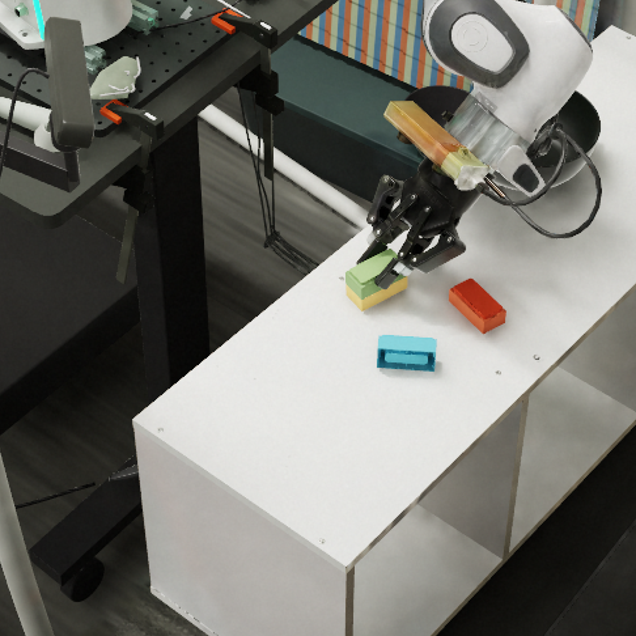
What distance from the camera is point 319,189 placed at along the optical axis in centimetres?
337.1

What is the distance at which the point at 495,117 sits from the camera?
1.945 meters

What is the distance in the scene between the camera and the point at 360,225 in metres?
3.322

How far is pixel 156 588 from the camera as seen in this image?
6.995ft

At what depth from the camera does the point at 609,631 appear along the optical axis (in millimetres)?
2393

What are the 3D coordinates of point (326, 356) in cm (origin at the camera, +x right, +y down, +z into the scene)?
(0.9, 4.2, 198.5)

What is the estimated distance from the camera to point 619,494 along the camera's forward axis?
2252 millimetres

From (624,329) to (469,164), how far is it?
462 millimetres

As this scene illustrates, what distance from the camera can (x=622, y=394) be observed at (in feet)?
7.631

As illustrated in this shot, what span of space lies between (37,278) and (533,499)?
1.090 m

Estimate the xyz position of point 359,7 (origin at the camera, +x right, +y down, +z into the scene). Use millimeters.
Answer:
(75, -564, 3263)

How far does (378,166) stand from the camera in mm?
3285

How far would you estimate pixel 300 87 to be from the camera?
10.906 ft

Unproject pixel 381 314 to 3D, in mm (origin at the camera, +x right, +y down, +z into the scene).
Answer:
(72, -4, 2029)

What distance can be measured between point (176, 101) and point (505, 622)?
30.04 inches
